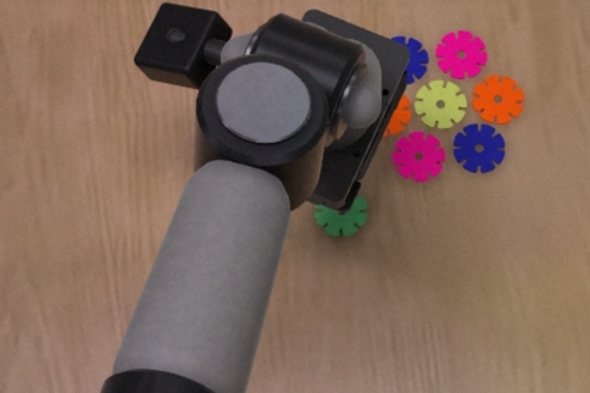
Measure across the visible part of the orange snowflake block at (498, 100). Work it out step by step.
Actual span ≈ 3.3 cm
Edge pixels: (472, 100), (523, 100)
Span in the image = 523 − 472 = 51 px
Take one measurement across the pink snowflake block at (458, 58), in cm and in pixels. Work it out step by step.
Actual span ≈ 3.0 cm
Edge pixels: (449, 74), (472, 35)
Span in the image = √((472 − 449)² + (74 − 35)²) = 45 px
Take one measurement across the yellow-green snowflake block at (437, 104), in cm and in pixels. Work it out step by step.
Actual span ≈ 3.3 cm
Edge pixels: (414, 104), (466, 104)
Span in the image = 466 − 414 = 52 px
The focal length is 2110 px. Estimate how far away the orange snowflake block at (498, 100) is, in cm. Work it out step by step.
Distance from the camera = focal length × actual span / span in the image = 2110 × 3.3 / 51 = 136.5 cm
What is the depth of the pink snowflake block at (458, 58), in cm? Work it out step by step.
Distance from the camera = focal length × actual span / span in the image = 2110 × 3.0 / 45 = 140.7 cm
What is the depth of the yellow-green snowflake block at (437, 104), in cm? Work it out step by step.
Distance from the camera = focal length × actual span / span in the image = 2110 × 3.3 / 52 = 133.9 cm
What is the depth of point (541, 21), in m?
1.35
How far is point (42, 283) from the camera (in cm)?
128.7
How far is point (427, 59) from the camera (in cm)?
134.0
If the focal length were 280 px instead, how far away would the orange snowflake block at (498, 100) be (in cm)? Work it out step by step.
Distance from the camera = focal length × actual span / span in the image = 280 × 3.3 / 51 = 18.1 cm
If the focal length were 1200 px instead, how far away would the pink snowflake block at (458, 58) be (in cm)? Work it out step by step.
Distance from the camera = focal length × actual span / span in the image = 1200 × 3.0 / 45 = 80.0 cm
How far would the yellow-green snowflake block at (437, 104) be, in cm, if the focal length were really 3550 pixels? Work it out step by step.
Distance from the camera = focal length × actual span / span in the image = 3550 × 3.3 / 52 = 225.3 cm
